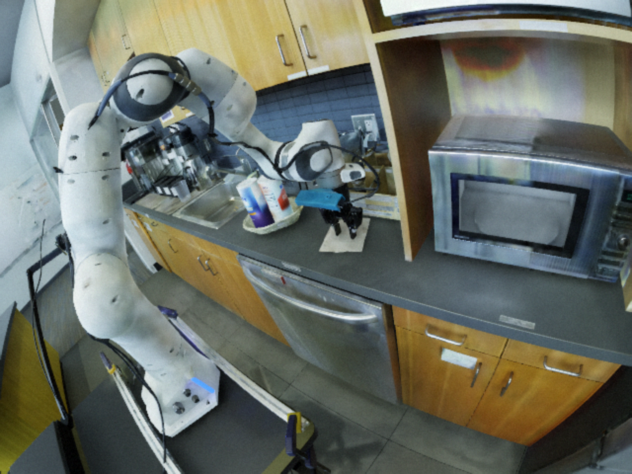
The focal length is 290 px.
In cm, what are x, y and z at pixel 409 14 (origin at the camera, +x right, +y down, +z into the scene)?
(15.7, -37.4, 35.9)

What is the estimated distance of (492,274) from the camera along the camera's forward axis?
1.868 feet

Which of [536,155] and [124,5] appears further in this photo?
[124,5]

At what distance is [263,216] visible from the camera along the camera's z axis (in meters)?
0.968

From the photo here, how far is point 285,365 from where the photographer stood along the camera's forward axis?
1.495 meters

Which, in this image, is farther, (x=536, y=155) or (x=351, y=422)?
(x=351, y=422)

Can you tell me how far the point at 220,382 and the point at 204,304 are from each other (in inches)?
66.83

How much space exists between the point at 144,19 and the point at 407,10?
4.724ft

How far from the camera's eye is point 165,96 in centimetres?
31.9

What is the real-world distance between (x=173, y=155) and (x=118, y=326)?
1736 millimetres

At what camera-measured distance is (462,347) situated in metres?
0.607

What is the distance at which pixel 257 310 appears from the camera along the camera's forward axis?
140.9 centimetres

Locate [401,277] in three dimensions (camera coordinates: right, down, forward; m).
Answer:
(0.203, 0.097, 0.653)

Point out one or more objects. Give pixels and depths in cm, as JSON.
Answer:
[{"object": "cabinet door", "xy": [533, 414], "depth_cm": 56.5}, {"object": "silver microwave", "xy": [533, 182], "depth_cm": 42.3}, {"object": "dishwasher door", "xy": [351, 331], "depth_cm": 82.5}]

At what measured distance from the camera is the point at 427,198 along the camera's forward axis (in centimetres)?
70.4

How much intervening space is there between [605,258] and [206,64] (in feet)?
2.827

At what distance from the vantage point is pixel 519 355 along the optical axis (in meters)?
0.495

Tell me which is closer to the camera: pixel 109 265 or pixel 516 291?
pixel 109 265
